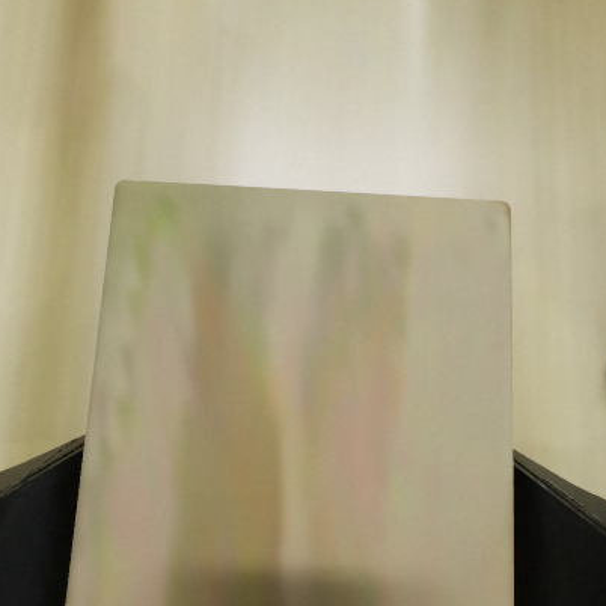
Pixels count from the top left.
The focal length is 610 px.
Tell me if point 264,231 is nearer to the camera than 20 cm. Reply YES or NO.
YES
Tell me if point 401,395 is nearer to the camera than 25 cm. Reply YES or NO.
YES
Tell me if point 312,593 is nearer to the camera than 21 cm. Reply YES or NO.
YES
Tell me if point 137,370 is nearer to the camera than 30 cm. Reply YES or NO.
YES
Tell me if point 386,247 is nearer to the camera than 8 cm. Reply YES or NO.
NO
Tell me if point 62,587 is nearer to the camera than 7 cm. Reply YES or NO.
NO
